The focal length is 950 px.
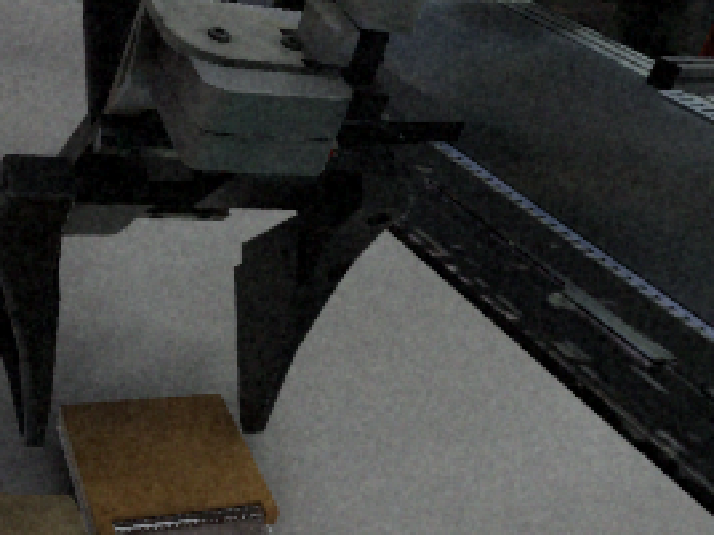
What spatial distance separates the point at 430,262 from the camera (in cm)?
57.1

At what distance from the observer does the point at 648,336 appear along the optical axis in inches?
21.44

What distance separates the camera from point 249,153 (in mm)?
239

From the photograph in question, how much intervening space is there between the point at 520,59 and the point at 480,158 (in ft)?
1.010

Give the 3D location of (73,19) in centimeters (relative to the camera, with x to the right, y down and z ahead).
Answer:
(-24.0, -20.9, 78.5)

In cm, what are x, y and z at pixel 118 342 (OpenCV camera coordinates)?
(-10.8, 3.4, 42.2)

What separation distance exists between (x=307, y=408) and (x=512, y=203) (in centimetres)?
29.9

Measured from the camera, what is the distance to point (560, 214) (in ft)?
2.216

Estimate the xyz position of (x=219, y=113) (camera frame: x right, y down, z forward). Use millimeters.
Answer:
(-33, -37, 227)

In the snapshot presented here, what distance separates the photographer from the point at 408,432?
42.5 cm

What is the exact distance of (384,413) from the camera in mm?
432

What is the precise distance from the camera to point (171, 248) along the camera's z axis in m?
0.506

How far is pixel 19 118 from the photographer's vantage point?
1.954ft

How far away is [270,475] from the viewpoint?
0.376 meters
